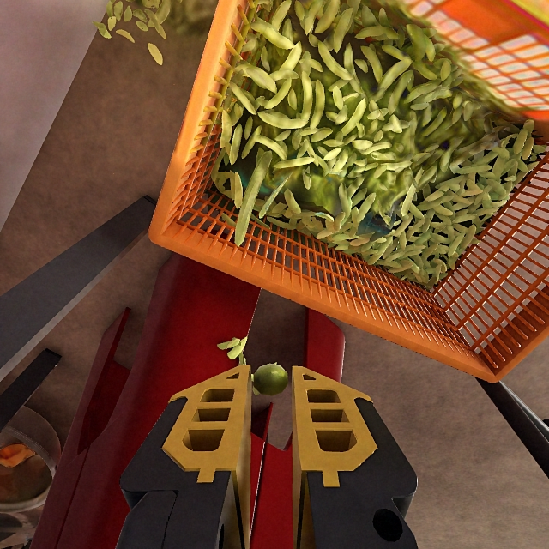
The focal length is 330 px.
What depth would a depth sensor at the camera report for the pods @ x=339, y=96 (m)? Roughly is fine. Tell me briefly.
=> 0.37 metres or so.
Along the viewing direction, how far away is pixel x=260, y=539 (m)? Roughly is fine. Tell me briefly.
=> 0.33 metres, roughly.
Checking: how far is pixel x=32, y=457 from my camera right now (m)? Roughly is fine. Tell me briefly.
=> Maybe 0.94 metres.
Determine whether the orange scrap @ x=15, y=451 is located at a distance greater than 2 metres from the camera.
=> No
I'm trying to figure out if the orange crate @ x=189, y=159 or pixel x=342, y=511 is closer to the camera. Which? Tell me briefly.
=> Pixel x=342, y=511, it seems.
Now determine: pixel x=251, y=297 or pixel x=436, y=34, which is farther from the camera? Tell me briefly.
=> That would be pixel x=251, y=297.
